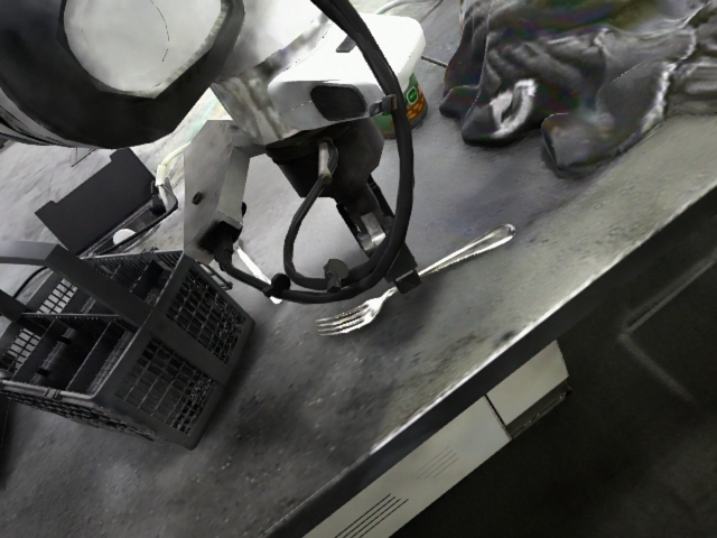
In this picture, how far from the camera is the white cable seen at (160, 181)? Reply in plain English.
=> It's about 84.7 centimetres away.
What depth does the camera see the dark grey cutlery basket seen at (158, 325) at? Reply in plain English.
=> I'd estimate 41.2 centimetres.
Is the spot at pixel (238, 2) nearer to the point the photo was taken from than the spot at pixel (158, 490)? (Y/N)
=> Y
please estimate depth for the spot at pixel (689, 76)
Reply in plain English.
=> Its depth is about 42.4 centimetres.
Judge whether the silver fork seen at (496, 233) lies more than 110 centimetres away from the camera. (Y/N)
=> N
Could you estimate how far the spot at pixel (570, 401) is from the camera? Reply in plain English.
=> 127.3 centimetres, roughly.
